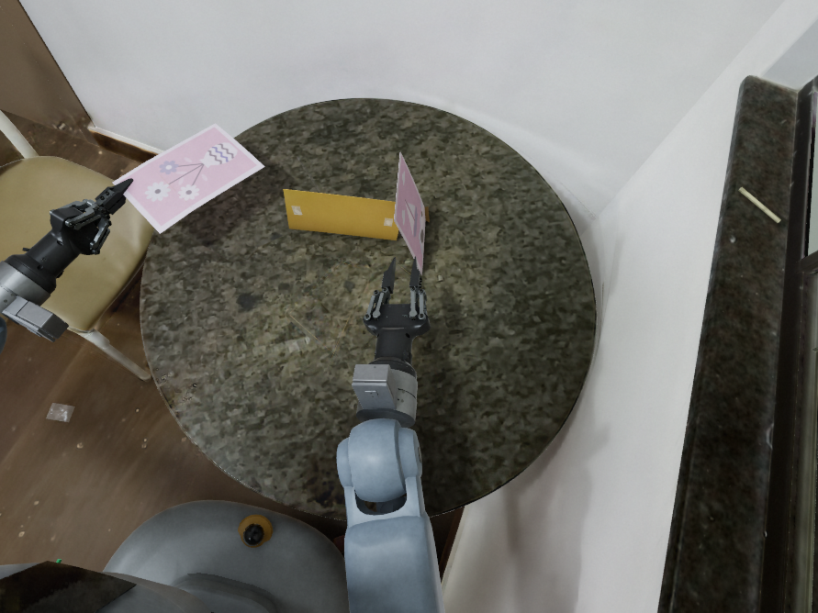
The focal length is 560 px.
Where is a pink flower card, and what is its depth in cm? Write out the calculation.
Location: (218, 167)
Opposite edges: (135, 208), (238, 142)
Span in pixels = √((238 − 135)² + (208 − 142)²) = 122 px
Physical span ≈ 18.7 cm
Distance from the camera = focal length × physical span / span in pixels = 560 × 18.7 / 122 = 85.8 cm
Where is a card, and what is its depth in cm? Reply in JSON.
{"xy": [408, 209], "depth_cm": 87.6}
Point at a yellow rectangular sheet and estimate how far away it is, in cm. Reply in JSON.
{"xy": [364, 210], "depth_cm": 89.6}
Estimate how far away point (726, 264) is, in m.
0.614
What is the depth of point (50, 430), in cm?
146.6
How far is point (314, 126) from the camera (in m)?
1.065
